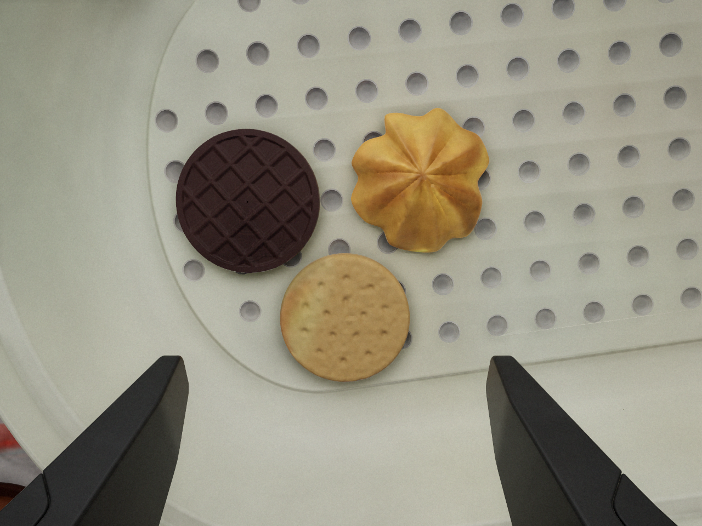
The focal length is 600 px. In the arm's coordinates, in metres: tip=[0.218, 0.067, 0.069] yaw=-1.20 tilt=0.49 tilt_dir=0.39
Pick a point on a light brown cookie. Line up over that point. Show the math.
Light brown cookie: pixel (344, 295)
Where the gripper would land: (343, 310)
Error right in the picture: about 0.001 m
Error up in the picture: about 0.004 m
Picture right, in the arm's axes = (cos(yaw), sin(yaw)) = (cos(-1.20), sin(-1.20)) = (0.362, -0.932)
Picture up, in the arm's axes = (-sin(yaw), cos(yaw)) = (0.932, 0.362)
Move = error right * picture right + error up * picture up = 0.001 * (0.362, -0.932) + 0.004 * (0.932, 0.362) = (0.004, 0.001) m
Target = tip + move = (0.218, 0.067) + (0.004, 0.001) = (0.222, 0.068) m
Distance to move = sqrt(0.004^2 + 0.001^2) = 0.004 m
Lined up already (within 0.02 m)? 0.004 < 0.02, so yes
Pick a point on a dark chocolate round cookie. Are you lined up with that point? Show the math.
Dark chocolate round cookie: pixel (253, 224)
Where the gripper would land: (343, 310)
Error right in the picture: about -0.028 m
Error up in the picture: about 0.027 m
Picture right, in the arm's axes = (cos(yaw), sin(yaw)) = (cos(-1.20), sin(-1.20)) = (0.362, -0.932)
Picture up, in the arm's axes = (-sin(yaw), cos(yaw)) = (0.932, 0.362)
Move = error right * picture right + error up * picture up = -0.028 * (0.362, -0.932) + 0.027 * (0.932, 0.362) = (0.015, 0.036) m
Target = tip + move = (0.218, 0.067) + (0.015, 0.036) = (0.233, 0.103) m
Distance to move = sqrt(0.015^2 + 0.036^2) = 0.039 m
Lined up (within 0.02 m)? 0.039 >= 0.02, so no
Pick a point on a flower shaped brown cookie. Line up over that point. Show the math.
Flower shaped brown cookie: pixel (423, 168)
Where the gripper would land: (343, 310)
Error right in the picture: about 0.024 m
Error up in the picture: about 0.044 m
Picture right, in the arm's axes = (cos(yaw), sin(yaw)) = (cos(-1.20), sin(-1.20)) = (0.362, -0.932)
Picture up, in the arm's axes = (-sin(yaw), cos(yaw)) = (0.932, 0.362)
Move = error right * picture right + error up * picture up = 0.024 * (0.362, -0.932) + 0.044 * (0.932, 0.362) = (0.050, -0.006) m
Target = tip + move = (0.218, 0.067) + (0.050, -0.006) = (0.268, 0.061) m
Distance to move = sqrt(0.050^2 + (-0.006)^2) = 0.050 m
Lined up already (within 0.02 m)? 0.050 >= 0.02, so no
